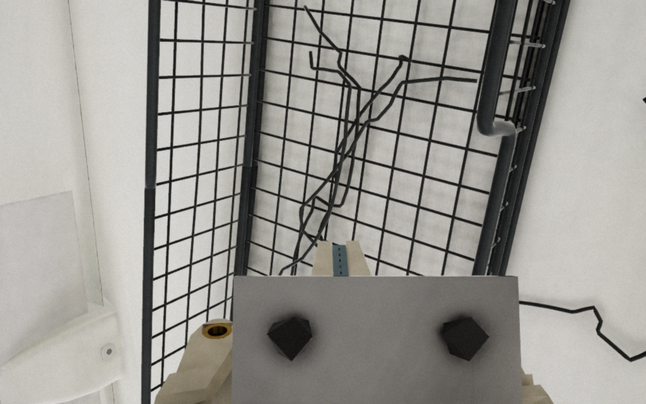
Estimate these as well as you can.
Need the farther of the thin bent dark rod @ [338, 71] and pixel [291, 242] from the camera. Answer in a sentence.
Comparing the thin bent dark rod @ [338, 71] with pixel [291, 242], the object at greater depth is pixel [291, 242].
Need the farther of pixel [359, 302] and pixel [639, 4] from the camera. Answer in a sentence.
Comparing pixel [359, 302] with pixel [639, 4], the object at greater depth is pixel [639, 4].
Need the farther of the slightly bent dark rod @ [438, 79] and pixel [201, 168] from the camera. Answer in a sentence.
Comparing the slightly bent dark rod @ [438, 79] with pixel [201, 168], the object at greater depth is pixel [201, 168].
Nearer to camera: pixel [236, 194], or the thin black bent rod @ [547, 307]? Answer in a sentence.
Out of pixel [236, 194] and the thin black bent rod @ [547, 307], closest to the camera is the thin black bent rod @ [547, 307].
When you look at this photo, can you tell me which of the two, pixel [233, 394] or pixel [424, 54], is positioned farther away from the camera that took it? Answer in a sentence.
Comparing pixel [424, 54] and pixel [233, 394], the more distant object is pixel [424, 54].
